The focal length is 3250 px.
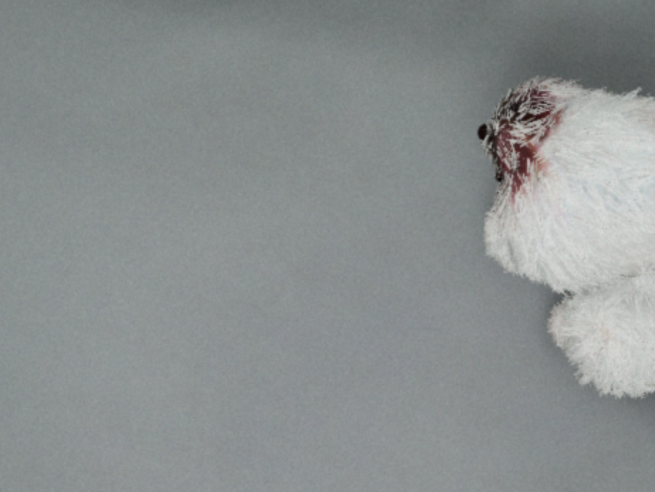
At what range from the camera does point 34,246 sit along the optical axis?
5.555 feet

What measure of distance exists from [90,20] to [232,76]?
0.269ft

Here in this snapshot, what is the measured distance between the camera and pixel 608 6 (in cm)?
167.0

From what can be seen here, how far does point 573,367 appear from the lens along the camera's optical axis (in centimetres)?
164.9

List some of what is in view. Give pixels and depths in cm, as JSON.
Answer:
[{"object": "white plush toy", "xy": [608, 219], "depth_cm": 145.3}]

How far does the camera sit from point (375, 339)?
166.4 cm

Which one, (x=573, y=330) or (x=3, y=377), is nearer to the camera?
(x=573, y=330)

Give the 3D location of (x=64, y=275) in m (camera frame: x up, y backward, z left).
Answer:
(-0.015, -1.689, 0.137)

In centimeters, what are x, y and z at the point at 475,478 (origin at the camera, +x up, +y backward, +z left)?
(-11.8, -164.8, -7.5)

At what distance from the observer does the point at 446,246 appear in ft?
5.46

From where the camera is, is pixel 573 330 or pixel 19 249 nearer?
pixel 573 330

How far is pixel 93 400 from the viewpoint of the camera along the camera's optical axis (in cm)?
167.9

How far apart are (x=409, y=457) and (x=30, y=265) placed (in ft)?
0.73

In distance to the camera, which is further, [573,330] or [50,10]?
[50,10]

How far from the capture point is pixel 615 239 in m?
1.46

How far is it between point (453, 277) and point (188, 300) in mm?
138

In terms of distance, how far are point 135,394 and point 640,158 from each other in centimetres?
34.8

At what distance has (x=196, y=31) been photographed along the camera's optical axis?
169.7 centimetres
